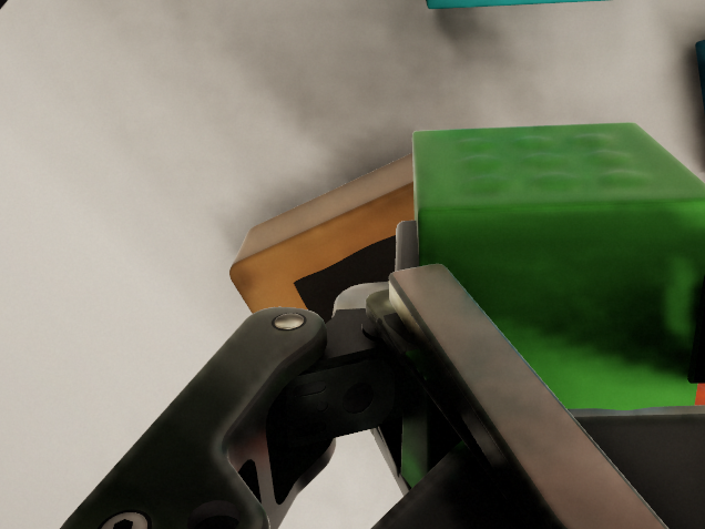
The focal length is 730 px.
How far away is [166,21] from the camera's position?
0.27 metres

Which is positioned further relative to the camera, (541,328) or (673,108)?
(673,108)

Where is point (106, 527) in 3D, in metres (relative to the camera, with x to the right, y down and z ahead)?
(-0.027, 0.028, 0.081)

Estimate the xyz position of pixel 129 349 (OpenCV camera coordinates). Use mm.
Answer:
(-101, 38, 335)

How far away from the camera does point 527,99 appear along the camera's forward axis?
0.27 metres

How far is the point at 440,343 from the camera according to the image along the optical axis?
0.324ft

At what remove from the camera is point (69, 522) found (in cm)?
8.3

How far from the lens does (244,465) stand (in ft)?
0.35

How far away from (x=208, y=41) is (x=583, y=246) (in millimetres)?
188

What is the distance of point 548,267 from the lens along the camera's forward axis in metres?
0.13

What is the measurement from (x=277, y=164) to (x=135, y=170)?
5.8cm

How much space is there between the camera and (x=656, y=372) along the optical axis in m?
0.14

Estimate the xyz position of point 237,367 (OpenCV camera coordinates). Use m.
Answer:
(-0.017, 0.015, 0.110)

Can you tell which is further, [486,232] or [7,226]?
[7,226]

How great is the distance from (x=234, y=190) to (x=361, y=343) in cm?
18.5

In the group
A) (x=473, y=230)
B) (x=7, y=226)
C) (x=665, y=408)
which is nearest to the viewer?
(x=665, y=408)

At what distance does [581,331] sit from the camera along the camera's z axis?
0.14 metres

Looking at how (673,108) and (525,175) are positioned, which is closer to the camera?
(525,175)

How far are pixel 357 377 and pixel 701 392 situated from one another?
20.3 cm

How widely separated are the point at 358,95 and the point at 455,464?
8.12 inches

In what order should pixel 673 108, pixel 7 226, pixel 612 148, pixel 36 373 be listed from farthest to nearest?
pixel 36 373
pixel 7 226
pixel 673 108
pixel 612 148

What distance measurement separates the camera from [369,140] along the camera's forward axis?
0.934 ft

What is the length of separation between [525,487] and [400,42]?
0.721ft
